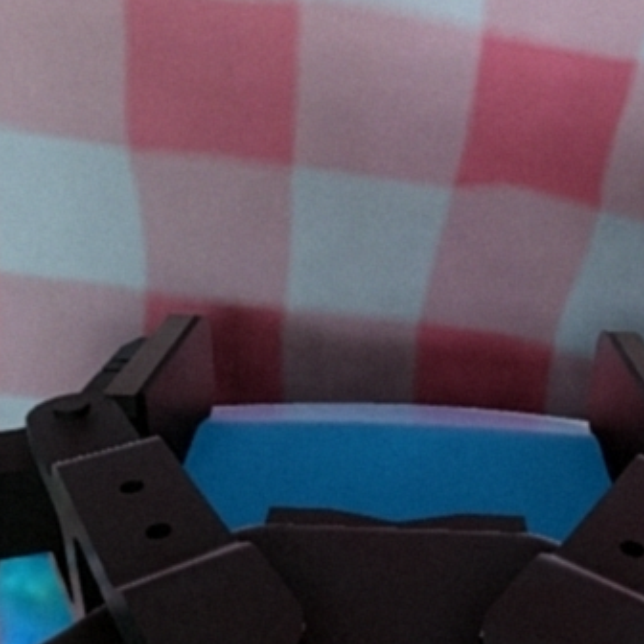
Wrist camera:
Point (574, 604) lies at roughly 6.2cm from the camera.
Measured from the camera, the farther of point (315, 459) and point (58, 493) is point (315, 459).
Relative to the camera, point (252, 518) sits at a depth of 12.6cm.
Between point (506, 629) and point (292, 539), the object deeper in the scene is point (292, 539).
From where the picture was taken, point (395, 625) is about 7.2cm away.
